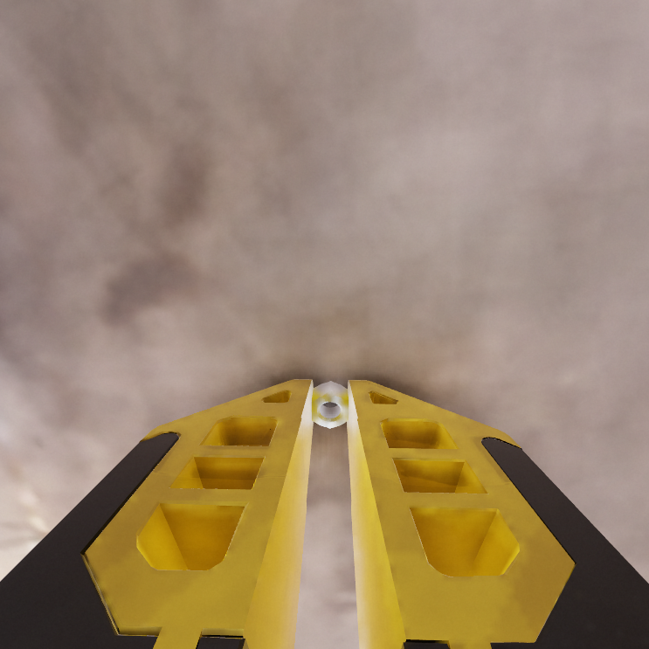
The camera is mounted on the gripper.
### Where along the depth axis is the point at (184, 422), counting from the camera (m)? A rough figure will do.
0.07m.

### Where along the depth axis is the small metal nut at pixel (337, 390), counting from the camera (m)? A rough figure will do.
0.09m.

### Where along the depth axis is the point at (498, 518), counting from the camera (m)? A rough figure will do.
0.05m.

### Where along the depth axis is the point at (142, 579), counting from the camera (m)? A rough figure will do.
0.04m.

